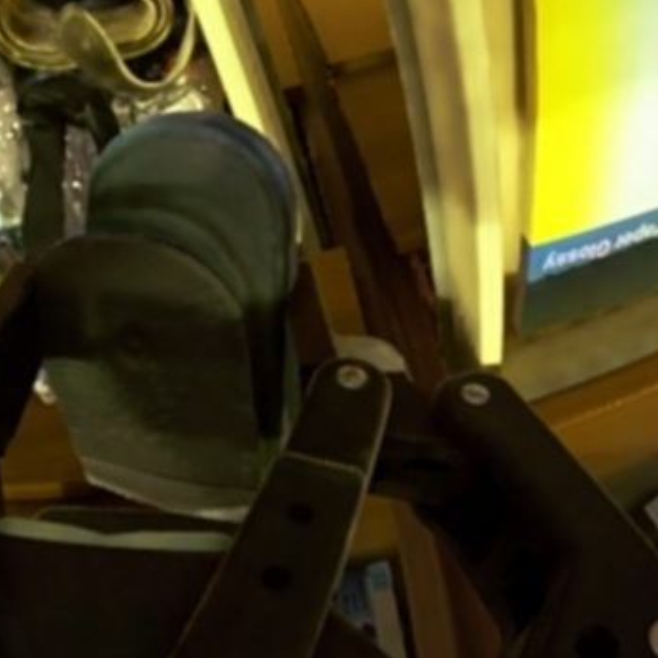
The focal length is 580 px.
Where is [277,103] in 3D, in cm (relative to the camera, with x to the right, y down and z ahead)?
(-3.8, -17.3, 41.7)

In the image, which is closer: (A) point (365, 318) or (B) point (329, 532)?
(B) point (329, 532)

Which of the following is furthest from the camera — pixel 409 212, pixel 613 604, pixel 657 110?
pixel 409 212

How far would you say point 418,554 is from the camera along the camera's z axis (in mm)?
226

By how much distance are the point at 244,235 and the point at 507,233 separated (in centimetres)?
24.9

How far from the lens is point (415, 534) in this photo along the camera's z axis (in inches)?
9.13

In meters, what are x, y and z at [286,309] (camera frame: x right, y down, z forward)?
(-0.008, -0.004, 0.113)

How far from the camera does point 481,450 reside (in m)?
0.082

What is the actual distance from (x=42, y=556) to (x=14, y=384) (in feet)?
0.165

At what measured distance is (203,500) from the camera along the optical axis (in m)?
0.136

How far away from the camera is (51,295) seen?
11.0 centimetres

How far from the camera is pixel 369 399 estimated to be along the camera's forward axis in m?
0.087

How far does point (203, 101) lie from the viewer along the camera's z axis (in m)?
0.317

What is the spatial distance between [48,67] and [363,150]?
21.9 centimetres

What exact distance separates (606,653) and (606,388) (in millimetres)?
219

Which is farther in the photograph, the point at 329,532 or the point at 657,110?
the point at 657,110

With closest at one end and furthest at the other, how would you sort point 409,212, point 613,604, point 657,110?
1. point 613,604
2. point 657,110
3. point 409,212

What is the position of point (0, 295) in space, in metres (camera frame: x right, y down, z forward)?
(-0.064, -0.004, 0.101)

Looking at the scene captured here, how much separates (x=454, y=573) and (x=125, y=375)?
163 millimetres

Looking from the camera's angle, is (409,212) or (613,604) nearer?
(613,604)

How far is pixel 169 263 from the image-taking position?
0.333 feet

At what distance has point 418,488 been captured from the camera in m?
0.095

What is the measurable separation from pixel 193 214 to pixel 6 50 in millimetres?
240
